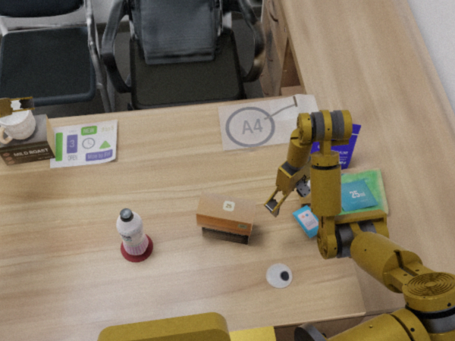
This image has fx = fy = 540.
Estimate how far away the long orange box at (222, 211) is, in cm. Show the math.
Physical size ≈ 15.2 cm
Endpoints: (197, 207), (253, 218)
Size in the image = √((253 - 197)² + (218 - 207)²) = 57 px
Depth = focal length × physical size / size in the image = 540 × 15.2 / 57 = 144.0 cm
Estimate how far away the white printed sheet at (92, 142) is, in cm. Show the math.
Physical size ≈ 19.3 cm
Endpoints: (55, 147), (116, 140)
Size in the image = √((116 - 55)² + (147 - 140)²) = 61 px
Depth = focal length × physical size / size in the image = 540 × 19.3 / 61 = 170.9 cm
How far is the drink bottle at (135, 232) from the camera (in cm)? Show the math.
Physical size ≈ 6.0 cm
Endpoints: (122, 238), (143, 230)
Size in the image = √((143 - 122)² + (238 - 230)²) = 22 px
Depth = focal length × physical size / size in the image = 540 × 6.0 / 22 = 147.3 cm
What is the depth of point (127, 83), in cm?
229.7
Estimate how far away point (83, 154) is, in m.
1.693
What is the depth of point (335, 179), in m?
1.134
